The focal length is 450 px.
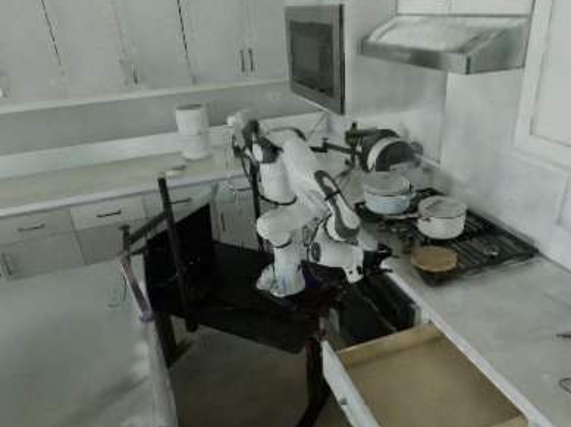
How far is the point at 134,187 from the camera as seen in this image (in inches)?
113.75

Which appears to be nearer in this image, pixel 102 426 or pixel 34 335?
pixel 102 426

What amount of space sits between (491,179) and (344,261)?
0.955 meters

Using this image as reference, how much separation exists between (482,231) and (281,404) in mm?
1386

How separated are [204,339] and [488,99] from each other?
2182 mm

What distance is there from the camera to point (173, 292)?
208.1 cm

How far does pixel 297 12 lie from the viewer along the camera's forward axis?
7.787 ft

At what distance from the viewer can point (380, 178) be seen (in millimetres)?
2250

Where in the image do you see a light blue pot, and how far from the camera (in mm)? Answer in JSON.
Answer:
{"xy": [383, 204], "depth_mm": 2124}

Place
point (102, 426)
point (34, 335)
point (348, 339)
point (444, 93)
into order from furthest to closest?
point (348, 339)
point (444, 93)
point (34, 335)
point (102, 426)

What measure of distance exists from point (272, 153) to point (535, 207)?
1125 mm

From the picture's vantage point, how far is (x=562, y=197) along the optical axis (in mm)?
1692

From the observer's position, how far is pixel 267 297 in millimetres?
2003

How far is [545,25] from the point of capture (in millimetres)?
1275

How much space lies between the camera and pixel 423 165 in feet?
8.360

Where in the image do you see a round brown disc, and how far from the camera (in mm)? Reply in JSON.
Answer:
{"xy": [446, 258], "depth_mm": 1735}

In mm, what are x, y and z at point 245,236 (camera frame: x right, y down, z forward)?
(-290, 177, 3316)

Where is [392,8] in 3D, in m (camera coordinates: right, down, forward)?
(0.481, -0.916, 1.976)
